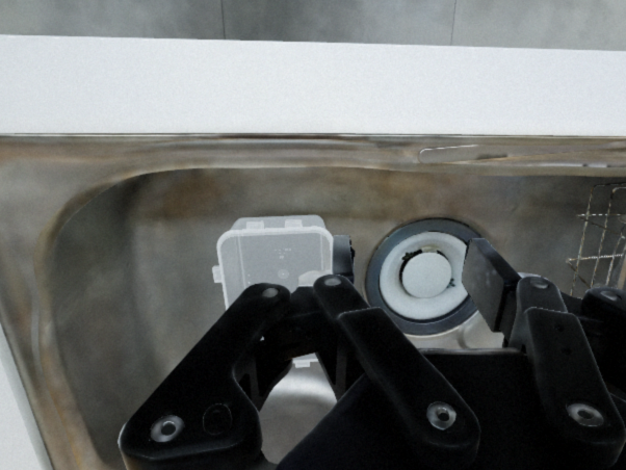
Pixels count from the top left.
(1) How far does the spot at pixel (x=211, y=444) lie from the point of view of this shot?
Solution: About 6.6 cm.
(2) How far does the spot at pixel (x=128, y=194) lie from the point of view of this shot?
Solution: About 44.6 cm.
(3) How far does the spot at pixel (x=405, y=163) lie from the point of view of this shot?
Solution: About 28.4 cm.
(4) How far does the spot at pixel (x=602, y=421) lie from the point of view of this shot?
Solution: About 6.1 cm.
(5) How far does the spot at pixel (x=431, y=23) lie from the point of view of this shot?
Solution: About 100.5 cm.
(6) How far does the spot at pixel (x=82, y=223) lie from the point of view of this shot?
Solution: About 38.0 cm.
